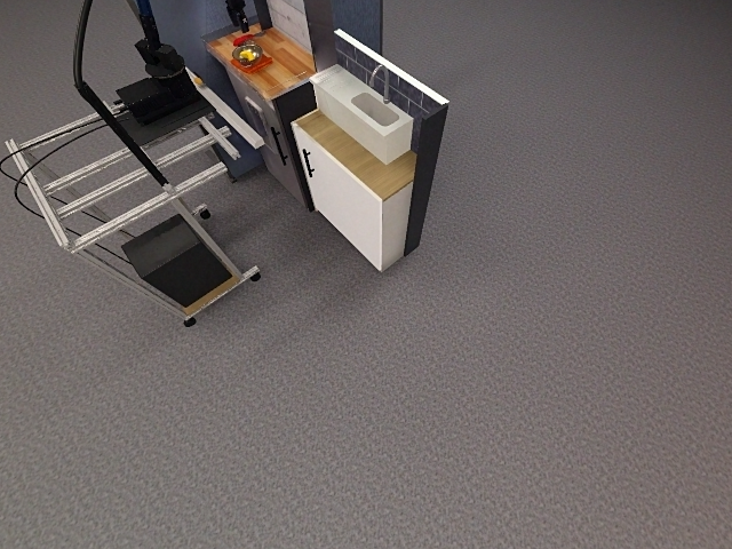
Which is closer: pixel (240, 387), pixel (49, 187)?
Pixel (49, 187).
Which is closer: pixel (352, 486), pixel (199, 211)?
Pixel (352, 486).
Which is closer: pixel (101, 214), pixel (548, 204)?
Pixel (101, 214).
